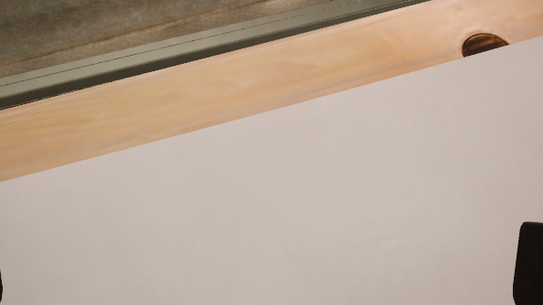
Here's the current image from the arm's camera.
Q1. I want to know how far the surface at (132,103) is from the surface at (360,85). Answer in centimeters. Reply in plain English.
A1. The direct distance between the surface at (132,103) and the surface at (360,85) works out to 22.4 centimeters.

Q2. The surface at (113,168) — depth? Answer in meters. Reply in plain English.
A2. Measured from the camera, the surface at (113,168) is 0.570 meters away.

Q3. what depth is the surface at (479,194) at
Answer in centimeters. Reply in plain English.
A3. The distance between the lens and the surface at (479,194) is 55.0 centimeters.

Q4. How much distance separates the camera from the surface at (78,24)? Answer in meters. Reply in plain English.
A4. The z-distance from the camera to the surface at (78,24) is 1.601 meters.

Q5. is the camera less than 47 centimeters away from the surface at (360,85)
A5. No.

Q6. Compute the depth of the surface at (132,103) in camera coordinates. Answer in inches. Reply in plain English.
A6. In this image, the depth of the surface at (132,103) is roughly 25.0 inches.

